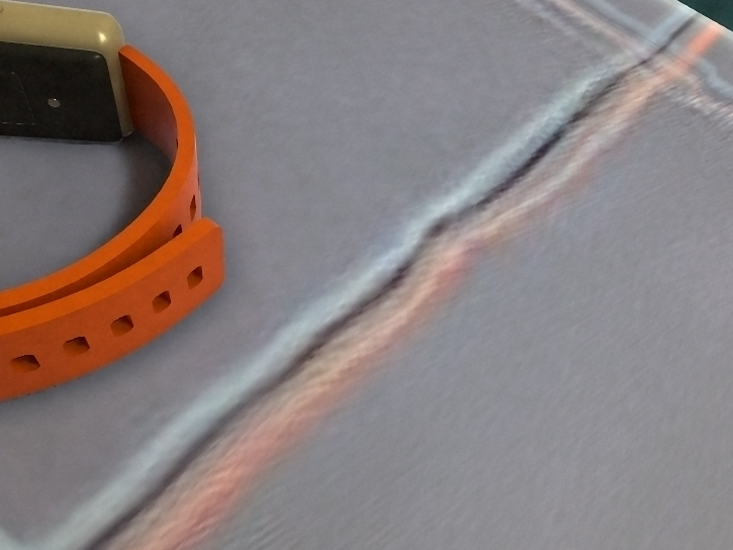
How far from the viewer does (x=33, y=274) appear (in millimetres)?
102

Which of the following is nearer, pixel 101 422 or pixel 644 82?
pixel 101 422

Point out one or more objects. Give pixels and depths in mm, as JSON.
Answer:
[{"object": "orange smart watch", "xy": [29, 348], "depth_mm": 81}]

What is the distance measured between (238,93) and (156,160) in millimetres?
24

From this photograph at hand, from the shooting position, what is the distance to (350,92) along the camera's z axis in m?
0.137

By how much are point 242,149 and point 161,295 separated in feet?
0.134

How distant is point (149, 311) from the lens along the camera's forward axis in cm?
9.0

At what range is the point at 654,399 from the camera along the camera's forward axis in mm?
108

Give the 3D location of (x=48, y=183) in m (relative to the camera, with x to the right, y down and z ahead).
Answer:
(-0.054, -0.016, 0.112)

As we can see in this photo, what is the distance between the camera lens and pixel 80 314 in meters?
0.081

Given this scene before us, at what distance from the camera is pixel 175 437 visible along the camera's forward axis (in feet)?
0.302

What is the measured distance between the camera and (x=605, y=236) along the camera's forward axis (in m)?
0.126

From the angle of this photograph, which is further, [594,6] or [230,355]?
[594,6]

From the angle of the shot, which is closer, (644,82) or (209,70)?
(209,70)

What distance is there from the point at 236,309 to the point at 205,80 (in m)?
0.054

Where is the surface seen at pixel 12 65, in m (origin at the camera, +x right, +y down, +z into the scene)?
(-0.054, -0.032, 0.102)

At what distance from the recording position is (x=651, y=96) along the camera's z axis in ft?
0.503

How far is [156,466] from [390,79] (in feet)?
0.314
